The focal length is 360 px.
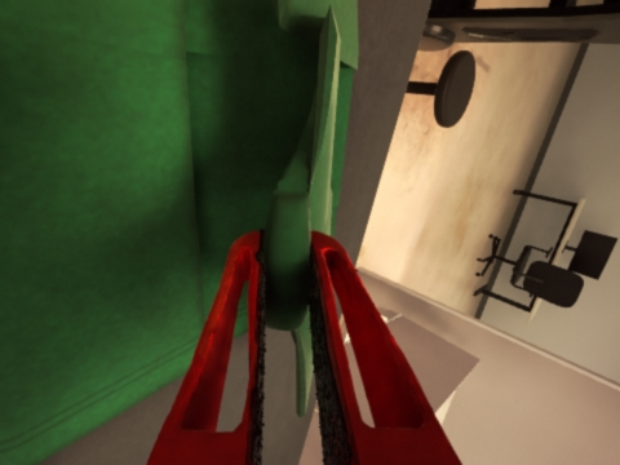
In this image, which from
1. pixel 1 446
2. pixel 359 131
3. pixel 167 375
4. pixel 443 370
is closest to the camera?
pixel 1 446

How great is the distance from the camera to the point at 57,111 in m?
0.093

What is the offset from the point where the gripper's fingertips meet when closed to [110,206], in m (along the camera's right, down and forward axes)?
(-0.058, -0.016, 0.005)

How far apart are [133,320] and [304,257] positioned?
0.085 metres

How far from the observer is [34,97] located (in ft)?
0.288

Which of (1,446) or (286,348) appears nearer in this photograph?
(1,446)

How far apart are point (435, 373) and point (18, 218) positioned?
1749 mm

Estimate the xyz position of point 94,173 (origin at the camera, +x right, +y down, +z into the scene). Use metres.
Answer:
(-0.067, -0.018, 0.106)

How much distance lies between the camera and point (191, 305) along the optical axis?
154 millimetres

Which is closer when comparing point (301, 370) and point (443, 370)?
point (301, 370)

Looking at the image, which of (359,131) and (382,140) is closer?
(359,131)

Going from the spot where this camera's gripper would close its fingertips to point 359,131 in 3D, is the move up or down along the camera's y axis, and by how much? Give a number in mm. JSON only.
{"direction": "up", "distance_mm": 70}

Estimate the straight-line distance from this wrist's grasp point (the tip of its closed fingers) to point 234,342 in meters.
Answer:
0.116

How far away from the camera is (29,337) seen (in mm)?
106

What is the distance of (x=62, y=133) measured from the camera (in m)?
0.095

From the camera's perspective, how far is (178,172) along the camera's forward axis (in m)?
0.128

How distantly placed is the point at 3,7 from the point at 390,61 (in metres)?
0.202

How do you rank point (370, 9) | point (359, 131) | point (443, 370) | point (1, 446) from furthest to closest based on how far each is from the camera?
point (443, 370), point (359, 131), point (370, 9), point (1, 446)

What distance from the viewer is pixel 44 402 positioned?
0.116m

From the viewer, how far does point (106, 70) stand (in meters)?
0.099

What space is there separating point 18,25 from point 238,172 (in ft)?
0.276

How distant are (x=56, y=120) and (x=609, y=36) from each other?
59.5 centimetres

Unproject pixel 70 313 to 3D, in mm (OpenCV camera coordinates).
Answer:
(-81, 27, 113)

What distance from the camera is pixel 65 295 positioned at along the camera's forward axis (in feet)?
0.362

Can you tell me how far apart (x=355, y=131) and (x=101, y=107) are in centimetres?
15.5

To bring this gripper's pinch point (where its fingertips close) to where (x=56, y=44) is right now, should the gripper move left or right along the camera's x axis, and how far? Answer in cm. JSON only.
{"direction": "left", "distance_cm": 5.9}

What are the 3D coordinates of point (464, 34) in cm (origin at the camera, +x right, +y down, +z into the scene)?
(21.6, -28.1, 53.4)
